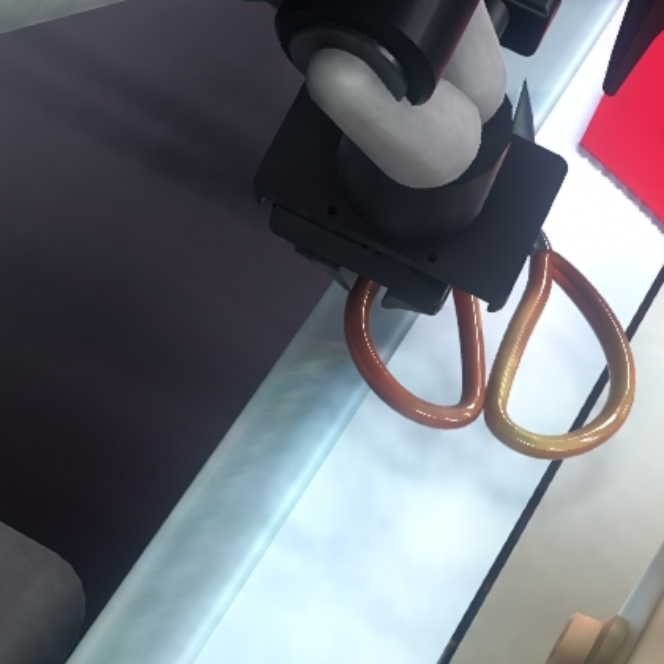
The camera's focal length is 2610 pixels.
How far does the camera sit from the orange handled scissors near x=585, y=300 in inches? Return JSON.
Answer:
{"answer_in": 41.9}
How far does the camera sit from the sewing machine stitch dial near x=578, y=650 in inches? Return JSON.
Answer:
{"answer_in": 28.7}
How far does the camera sit from the surface at x=596, y=347 in inches? Return JSON.
Answer:
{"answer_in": 44.3}
How far does the camera sit from the surface at x=633, y=562 in inches? Return JSON.
Answer:
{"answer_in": 41.3}
How far does the camera sit from the surface at x=525, y=461 in inches? Return JSON.
Answer:
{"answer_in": 42.1}
How far does the camera sit from the surface at x=339, y=396 in inches? Return JSON.
Answer:
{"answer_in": 42.1}
